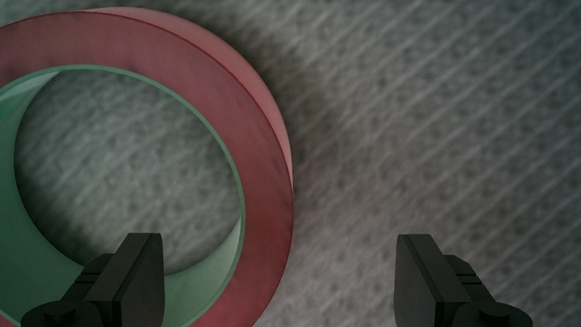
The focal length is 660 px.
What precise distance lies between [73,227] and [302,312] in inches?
3.30

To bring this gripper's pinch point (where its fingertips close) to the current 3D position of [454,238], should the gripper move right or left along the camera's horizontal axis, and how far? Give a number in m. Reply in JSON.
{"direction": "right", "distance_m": 0.059}

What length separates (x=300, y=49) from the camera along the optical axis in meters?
0.21

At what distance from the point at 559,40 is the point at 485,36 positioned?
0.077 feet

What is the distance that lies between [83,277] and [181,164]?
8.8 centimetres

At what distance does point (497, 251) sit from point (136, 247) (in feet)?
0.45

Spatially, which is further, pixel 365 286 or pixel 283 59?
pixel 365 286

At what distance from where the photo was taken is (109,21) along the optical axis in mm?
163

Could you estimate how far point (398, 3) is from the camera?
0.21 m

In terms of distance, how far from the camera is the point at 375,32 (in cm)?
20.8

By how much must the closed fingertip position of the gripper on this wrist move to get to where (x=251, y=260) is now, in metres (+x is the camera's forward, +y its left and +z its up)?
(0.028, 0.008, 0.000)

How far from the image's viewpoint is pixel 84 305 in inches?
4.37

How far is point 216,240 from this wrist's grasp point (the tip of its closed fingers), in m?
0.08

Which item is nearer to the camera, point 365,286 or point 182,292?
point 182,292

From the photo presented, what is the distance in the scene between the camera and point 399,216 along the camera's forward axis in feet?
0.73

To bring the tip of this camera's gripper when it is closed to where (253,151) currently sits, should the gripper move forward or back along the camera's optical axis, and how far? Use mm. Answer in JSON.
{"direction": "forward", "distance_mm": 21}

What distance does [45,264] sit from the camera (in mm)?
214

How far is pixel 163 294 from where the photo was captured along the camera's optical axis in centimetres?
15.4

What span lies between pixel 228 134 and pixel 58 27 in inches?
1.94

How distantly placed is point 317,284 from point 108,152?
0.08 m

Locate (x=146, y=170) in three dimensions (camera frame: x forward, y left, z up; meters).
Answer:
(0.219, 0.048, -0.002)

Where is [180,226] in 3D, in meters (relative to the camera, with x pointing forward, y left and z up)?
(0.224, 0.037, -0.021)

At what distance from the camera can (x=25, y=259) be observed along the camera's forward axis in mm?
207

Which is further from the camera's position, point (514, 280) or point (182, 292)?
point (514, 280)

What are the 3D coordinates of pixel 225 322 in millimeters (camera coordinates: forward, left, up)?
(184, 18, -44)
